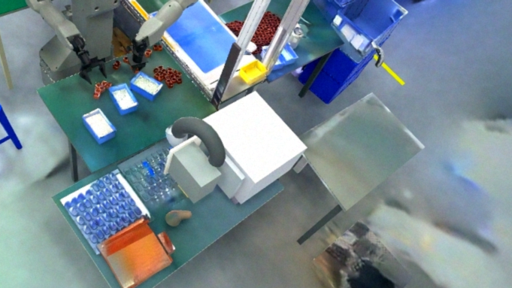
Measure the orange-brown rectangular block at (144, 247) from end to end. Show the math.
Actual size ≈ 29.9 cm
Edge pixels: (111, 269), (166, 235)
Apparent size = √((166 − 111)² + (269 − 235)²) = 65 px
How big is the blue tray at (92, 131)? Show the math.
Actual size ≈ 17.5 cm
Edge pixels: (89, 112), (109, 139)
Apparent size = √((109 − 89)² + (139 − 112)²) = 34 px
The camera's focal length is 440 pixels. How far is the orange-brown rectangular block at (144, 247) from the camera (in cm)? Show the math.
Distance from the camera = focal length × actual size / apparent size = 440 × 29.9 / 65 = 202.4 cm
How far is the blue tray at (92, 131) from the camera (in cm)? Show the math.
Distance from the camera = focal length × actual size / apparent size = 440 × 17.5 / 34 = 226.5 cm
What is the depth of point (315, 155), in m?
2.69
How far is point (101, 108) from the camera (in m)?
2.43
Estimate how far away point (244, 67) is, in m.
2.78
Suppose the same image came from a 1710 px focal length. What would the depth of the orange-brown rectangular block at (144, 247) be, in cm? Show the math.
Distance from the camera = focal length × actual size / apparent size = 1710 × 29.9 / 65 = 786.6 cm
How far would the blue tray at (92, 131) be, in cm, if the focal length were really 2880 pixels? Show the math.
Distance from the camera = focal length × actual size / apparent size = 2880 × 17.5 / 34 = 1482.4 cm
